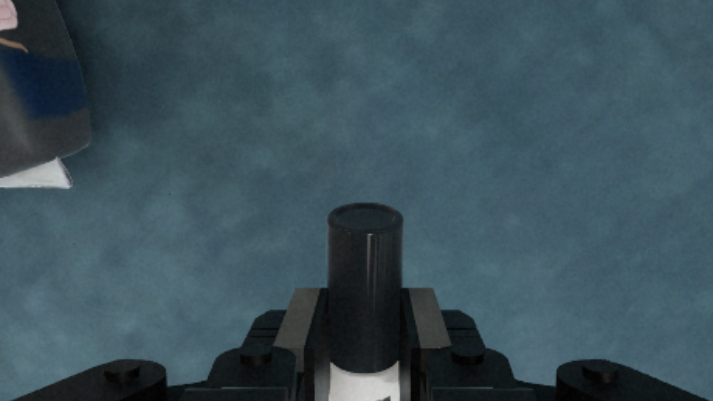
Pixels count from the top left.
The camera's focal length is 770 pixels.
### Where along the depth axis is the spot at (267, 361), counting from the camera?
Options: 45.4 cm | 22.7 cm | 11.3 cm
11.3 cm

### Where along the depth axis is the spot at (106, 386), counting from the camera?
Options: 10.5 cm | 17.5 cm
10.5 cm

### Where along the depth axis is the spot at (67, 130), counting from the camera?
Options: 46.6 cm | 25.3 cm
25.3 cm

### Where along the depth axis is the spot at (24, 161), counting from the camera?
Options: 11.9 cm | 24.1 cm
24.1 cm

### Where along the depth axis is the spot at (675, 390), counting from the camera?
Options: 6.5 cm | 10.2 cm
10.2 cm

